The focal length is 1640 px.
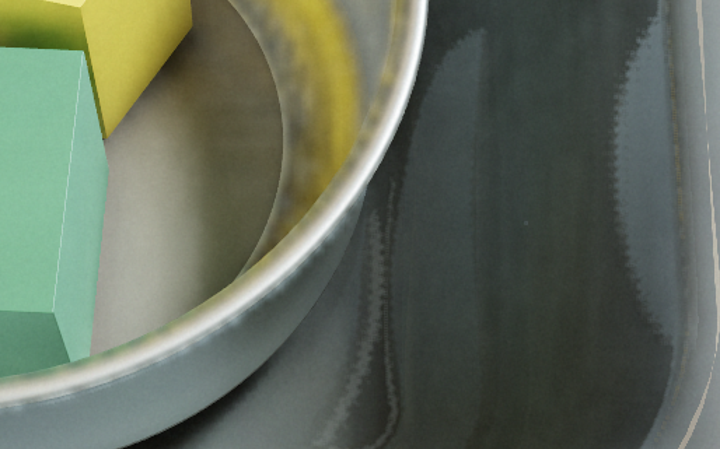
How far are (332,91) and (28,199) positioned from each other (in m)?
0.066

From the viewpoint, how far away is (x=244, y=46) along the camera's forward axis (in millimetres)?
267

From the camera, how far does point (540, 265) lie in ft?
0.764

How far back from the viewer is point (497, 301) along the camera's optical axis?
24.3 cm

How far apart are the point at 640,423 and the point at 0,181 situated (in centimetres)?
8.7

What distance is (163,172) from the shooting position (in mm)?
257

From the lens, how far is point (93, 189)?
0.237 meters

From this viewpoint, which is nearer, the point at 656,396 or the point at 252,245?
the point at 656,396

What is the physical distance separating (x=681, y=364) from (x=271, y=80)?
102mm

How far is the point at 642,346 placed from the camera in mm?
196

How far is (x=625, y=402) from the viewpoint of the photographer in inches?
7.69

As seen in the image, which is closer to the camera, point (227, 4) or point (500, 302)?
point (500, 302)

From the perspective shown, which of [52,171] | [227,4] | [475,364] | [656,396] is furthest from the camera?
[227,4]

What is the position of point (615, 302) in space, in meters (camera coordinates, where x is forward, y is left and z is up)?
(0.206, -0.032, -0.010)

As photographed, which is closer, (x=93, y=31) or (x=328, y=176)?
(x=93, y=31)

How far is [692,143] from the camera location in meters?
0.194

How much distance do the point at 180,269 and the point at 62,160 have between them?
41 mm

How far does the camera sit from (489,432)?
0.236 meters

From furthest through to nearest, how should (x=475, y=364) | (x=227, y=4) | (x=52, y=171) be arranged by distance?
(x=227, y=4), (x=475, y=364), (x=52, y=171)

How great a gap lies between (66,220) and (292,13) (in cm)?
7.1

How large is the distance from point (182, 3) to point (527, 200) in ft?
0.206

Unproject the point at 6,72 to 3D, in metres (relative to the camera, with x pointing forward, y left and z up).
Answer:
(0.219, 0.048, 0.021)

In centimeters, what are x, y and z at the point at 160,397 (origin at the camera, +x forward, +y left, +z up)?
(21.7, 2.6, -2.3)
